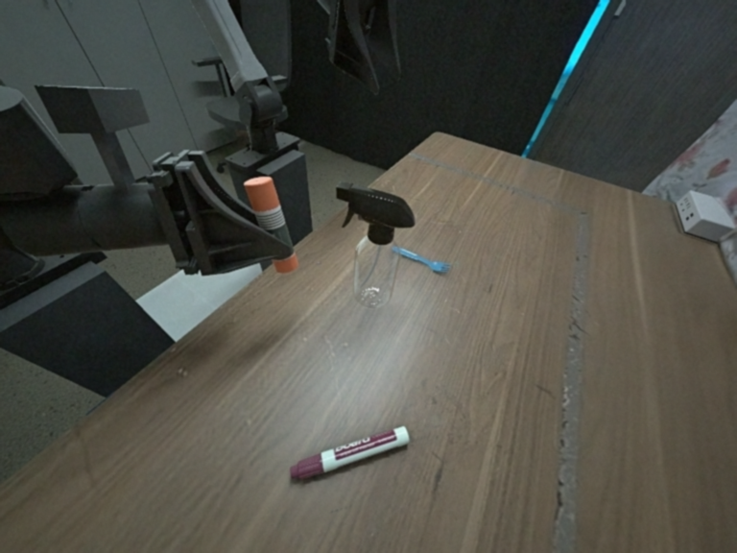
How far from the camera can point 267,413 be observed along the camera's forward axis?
0.305m

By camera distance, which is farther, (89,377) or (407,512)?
(89,377)

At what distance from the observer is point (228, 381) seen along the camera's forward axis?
0.325 m

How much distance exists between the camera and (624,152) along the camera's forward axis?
1.532m

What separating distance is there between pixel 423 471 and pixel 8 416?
5.256 ft

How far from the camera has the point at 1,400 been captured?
3.381 ft

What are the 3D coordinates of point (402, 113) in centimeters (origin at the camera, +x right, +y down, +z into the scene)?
(25.5, -121.7, 201.3)

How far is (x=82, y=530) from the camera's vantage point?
0.770 ft

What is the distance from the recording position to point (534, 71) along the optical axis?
58.87 inches

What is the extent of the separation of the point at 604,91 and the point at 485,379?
1901 millimetres

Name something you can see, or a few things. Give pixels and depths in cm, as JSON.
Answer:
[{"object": "glue stick", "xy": [267, 222], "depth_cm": 27.4}, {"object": "white box", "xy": [698, 224], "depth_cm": 58.8}, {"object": "clear spray bottle", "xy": [381, 273], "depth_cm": 33.5}, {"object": "black sprayer", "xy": [378, 205], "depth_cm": 28.6}, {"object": "dark red marker", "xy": [387, 439], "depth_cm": 28.3}]

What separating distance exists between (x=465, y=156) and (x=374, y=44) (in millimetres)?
449

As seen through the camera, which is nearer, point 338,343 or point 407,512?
point 407,512

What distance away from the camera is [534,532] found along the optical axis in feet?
0.843

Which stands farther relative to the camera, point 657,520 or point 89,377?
point 89,377

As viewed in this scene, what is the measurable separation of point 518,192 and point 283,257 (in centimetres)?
62.6

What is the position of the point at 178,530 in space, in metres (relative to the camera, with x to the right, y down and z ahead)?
(-0.168, 0.226, 0.239)

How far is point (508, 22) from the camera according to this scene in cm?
143.2
